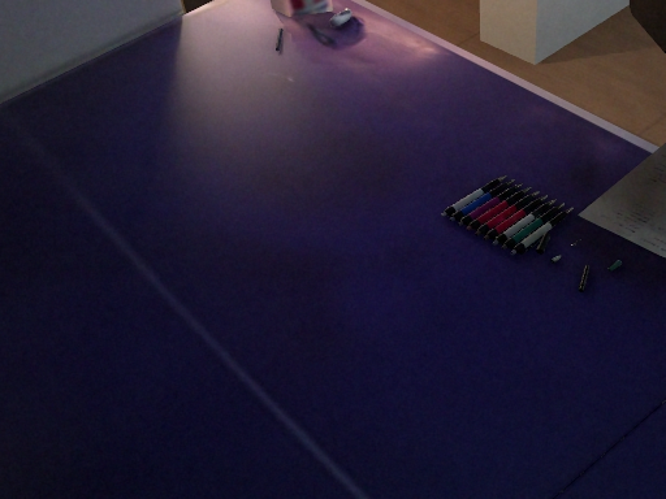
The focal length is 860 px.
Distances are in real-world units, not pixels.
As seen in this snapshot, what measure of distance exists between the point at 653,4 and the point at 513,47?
66.02 inches

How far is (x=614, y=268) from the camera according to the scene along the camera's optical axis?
1249mm

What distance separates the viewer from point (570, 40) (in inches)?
120.51

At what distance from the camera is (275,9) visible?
193.7 cm

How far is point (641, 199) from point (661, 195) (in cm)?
3.1

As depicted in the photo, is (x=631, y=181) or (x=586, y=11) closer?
(x=631, y=181)

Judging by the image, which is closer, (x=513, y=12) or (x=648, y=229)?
(x=648, y=229)

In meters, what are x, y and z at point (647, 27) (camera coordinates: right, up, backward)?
(0.517, 0.365, -1.415)

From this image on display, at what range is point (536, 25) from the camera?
2888 mm

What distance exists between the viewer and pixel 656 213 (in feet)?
4.328

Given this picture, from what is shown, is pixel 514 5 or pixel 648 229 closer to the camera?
pixel 648 229

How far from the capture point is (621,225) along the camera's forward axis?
4.303ft

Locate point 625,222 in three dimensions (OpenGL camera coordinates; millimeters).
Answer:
(447, 41, -1314)

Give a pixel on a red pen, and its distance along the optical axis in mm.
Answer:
[492, 221], 1341 mm

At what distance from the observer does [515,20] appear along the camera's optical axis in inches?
116.16

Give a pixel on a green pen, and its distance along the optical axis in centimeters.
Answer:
(537, 224), 132.7 centimeters

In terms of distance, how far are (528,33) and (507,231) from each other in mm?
1809

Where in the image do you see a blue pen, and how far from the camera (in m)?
(467, 209), 1.370 m

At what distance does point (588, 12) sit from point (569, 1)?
0.473 ft

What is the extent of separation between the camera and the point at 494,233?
1324 millimetres
